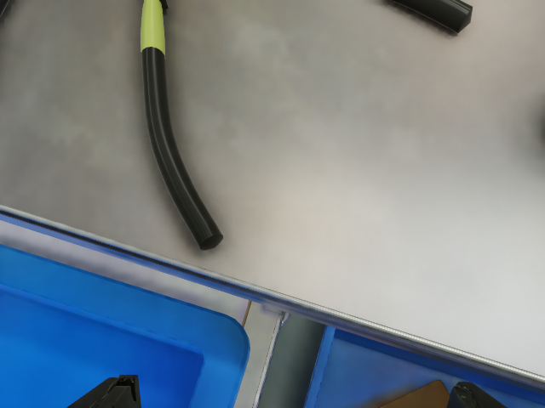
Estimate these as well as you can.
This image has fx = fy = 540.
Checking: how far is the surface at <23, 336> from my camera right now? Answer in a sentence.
The surface at <23, 336> appears at a camera distance of 30.1 cm.
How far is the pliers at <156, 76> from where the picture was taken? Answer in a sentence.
In this image, the depth of the pliers at <156, 76> is roughly 18.8 cm.
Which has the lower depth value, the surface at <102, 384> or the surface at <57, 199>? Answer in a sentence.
Comparing how far the surface at <102, 384> and the surface at <57, 199> are from the camera, the nearer is the surface at <102, 384>.
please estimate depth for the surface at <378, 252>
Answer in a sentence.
From the viewpoint of this photo, the surface at <378, 252> is 17.8 cm away.
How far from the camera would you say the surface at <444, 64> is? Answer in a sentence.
The camera's distance to the surface at <444, 64> comes out to 20.0 cm.
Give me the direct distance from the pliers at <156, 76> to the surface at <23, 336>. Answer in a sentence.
distance from the pliers at <156, 76> to the surface at <23, 336> is roughly 19.1 cm
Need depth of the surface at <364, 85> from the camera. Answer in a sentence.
Relative to the camera, the surface at <364, 85> sits at a depth of 19.9 cm.
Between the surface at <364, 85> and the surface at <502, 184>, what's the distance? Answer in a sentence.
In the real scene, the surface at <364, 85> and the surface at <502, 184> are separated by 6.0 cm, point to point.
